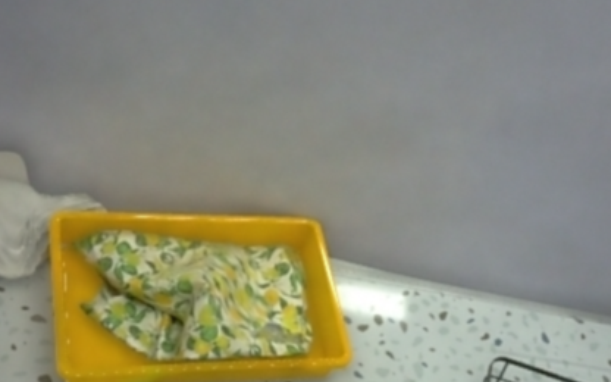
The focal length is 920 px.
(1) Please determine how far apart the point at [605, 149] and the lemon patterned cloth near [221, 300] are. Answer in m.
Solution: 0.55 m
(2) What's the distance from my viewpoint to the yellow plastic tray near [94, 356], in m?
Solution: 1.20 m
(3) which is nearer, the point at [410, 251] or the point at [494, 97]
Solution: the point at [494, 97]
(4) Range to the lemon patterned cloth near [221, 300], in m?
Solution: 1.21 m
